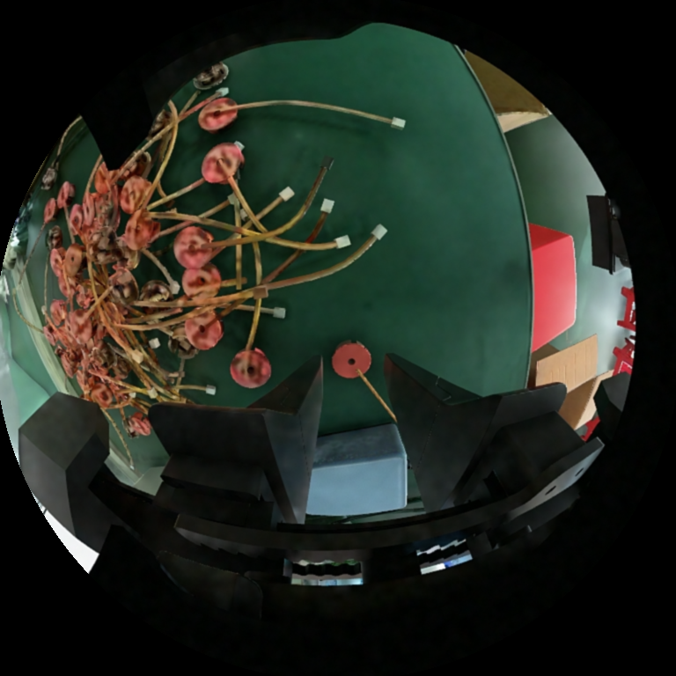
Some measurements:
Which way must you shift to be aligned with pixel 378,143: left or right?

Looks like right.

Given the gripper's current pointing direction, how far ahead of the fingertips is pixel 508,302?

0.013 metres forward.

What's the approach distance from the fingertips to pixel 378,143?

Approx. 0.012 metres.

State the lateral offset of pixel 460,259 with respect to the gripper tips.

Around 0.056 metres right.

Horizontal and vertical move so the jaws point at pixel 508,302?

Jog 0.096 metres right and 0.030 metres up.

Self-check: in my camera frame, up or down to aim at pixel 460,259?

Up in the wrist-cam view.

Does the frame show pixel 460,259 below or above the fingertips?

Pixel 460,259 appears above the fingertips in the frame.

